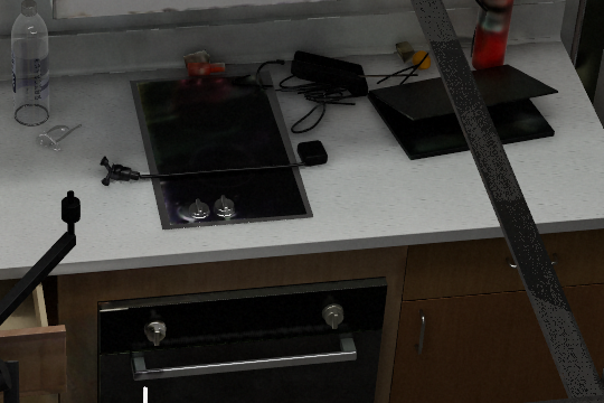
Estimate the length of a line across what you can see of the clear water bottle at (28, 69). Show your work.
True size ≈ 7.6 cm
Edge pixels: (12, 69), (48, 69)
Size in pixels = 48 - 12 = 36 px
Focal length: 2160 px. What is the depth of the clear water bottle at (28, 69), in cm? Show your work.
Distance = focal length · true size / size in pixels = 2160 · 7.6 / 36 = 456.0 cm
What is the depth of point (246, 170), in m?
4.513
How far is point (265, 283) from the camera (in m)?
4.447
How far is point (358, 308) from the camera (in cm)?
450.5
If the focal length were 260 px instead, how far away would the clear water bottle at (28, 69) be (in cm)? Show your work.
Distance = focal length · true size / size in pixels = 260 · 7.6 / 36 = 54.9 cm
